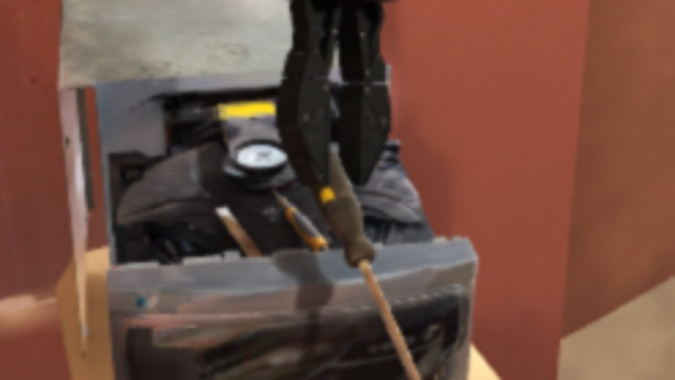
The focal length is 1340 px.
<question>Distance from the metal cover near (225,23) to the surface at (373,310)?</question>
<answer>47.6 centimetres.</answer>
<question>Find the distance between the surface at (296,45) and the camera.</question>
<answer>93.0 centimetres.</answer>
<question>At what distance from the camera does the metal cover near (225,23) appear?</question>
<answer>135.5 centimetres.</answer>
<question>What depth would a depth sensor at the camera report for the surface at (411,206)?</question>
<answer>112.4 centimetres.</answer>
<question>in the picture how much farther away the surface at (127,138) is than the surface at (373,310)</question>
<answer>28.2 centimetres.</answer>
